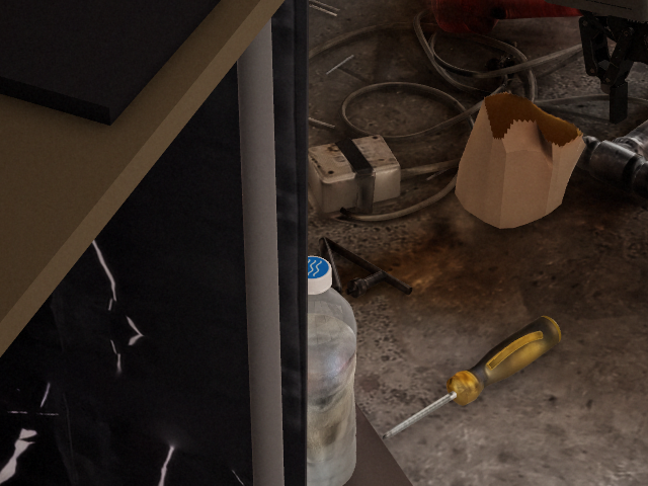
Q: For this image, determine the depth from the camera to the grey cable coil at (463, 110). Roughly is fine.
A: 2.8 m
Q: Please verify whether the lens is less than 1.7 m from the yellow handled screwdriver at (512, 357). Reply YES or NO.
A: NO
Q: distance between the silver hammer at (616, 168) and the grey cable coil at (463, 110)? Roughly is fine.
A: 0.2 m
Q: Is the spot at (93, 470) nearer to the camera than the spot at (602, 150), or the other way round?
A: The spot at (93, 470)
